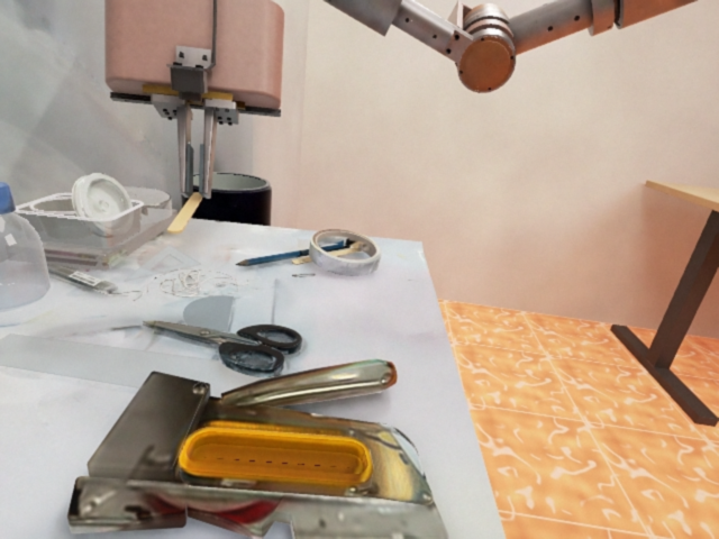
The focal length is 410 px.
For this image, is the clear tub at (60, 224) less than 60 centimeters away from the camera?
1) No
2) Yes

2)

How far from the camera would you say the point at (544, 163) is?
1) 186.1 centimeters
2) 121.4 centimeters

1)

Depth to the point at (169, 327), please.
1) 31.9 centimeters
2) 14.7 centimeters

1)

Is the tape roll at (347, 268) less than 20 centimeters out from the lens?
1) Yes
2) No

2)

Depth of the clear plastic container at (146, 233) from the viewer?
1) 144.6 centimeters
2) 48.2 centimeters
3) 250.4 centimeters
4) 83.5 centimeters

2)

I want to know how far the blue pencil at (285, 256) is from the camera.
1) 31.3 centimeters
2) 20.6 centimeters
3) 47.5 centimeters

3)

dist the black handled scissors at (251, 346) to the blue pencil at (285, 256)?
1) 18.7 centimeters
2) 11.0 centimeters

1)

